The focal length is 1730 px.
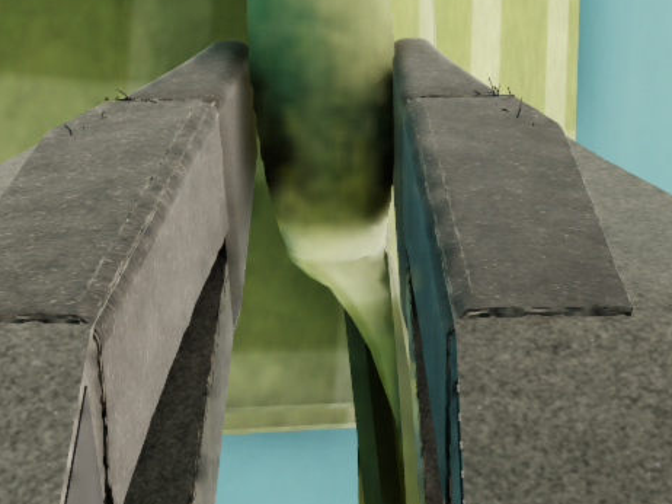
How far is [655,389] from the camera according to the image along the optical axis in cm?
9.1

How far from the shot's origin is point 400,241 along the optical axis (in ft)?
0.509

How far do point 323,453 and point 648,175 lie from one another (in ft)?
0.274

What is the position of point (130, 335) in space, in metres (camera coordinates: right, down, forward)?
(-0.012, 0.005, 0.105)

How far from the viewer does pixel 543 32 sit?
0.928 feet

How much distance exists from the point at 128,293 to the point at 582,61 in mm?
221

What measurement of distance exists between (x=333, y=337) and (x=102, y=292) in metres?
0.181

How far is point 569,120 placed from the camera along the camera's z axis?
0.301 metres

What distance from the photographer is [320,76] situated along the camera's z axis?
0.153 m

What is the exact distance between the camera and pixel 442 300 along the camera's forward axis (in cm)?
10.0

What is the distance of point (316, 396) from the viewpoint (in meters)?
0.280

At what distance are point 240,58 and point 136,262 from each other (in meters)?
0.055

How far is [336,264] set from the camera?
0.588ft

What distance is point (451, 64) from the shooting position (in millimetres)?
153

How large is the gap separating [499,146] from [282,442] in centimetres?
16.8

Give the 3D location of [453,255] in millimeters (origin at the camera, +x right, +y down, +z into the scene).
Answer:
(7, 0, 104)

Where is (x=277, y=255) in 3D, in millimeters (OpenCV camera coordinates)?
(-9, 1, 274)

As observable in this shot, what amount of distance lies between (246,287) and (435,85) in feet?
0.423
